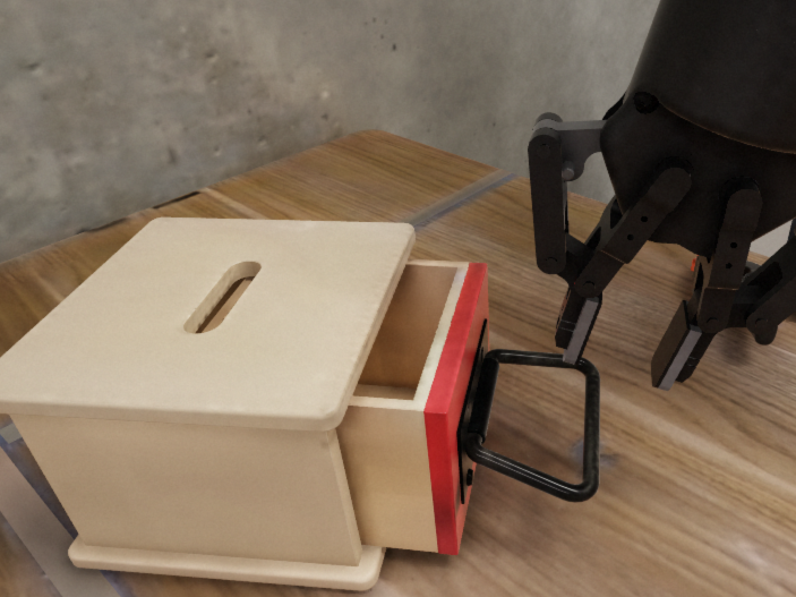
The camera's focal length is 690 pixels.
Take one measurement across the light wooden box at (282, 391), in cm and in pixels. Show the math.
Actual size ≈ 18.1 cm
Opposite edges: (278, 584), (287, 219)
Size in pixels = sqrt((287 - 278)^2 + (584 - 219)^2) = 365 px
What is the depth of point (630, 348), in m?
0.453
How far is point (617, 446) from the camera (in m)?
0.381
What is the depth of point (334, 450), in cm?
27.4
